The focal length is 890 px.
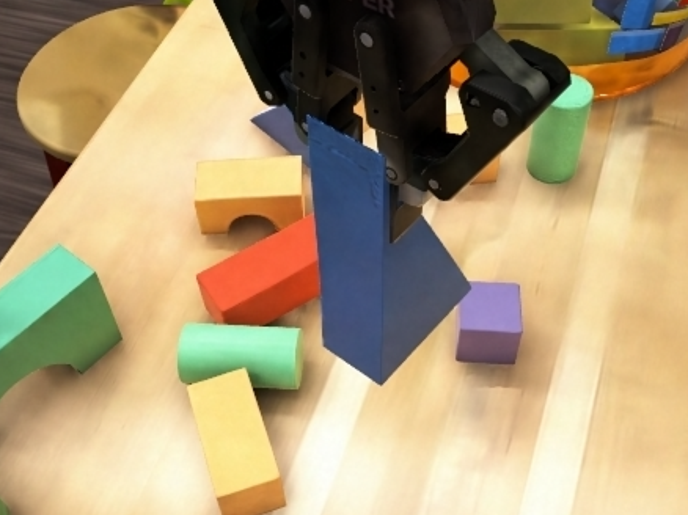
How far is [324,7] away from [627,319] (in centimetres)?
38.0

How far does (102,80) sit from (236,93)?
609 millimetres

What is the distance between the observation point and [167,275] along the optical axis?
0.623m

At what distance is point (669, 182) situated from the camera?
0.660 metres

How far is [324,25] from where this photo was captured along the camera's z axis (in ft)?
0.936

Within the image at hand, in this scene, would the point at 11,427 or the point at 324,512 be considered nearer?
the point at 324,512

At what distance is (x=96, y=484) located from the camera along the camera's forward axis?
1.729 feet

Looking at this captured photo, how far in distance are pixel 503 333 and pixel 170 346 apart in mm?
215

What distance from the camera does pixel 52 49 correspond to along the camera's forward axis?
1330mm

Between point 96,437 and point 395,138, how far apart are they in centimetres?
33.5

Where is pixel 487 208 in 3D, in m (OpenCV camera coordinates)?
(0.104, -0.036, 0.651)

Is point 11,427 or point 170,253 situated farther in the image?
point 170,253

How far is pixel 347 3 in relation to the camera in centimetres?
27.7

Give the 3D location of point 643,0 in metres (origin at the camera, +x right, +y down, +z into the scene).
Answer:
(0.216, -0.186, 0.654)

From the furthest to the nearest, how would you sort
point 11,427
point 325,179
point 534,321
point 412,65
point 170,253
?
point 170,253 → point 534,321 → point 11,427 → point 325,179 → point 412,65

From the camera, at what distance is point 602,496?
514mm

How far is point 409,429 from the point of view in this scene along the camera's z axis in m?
0.543

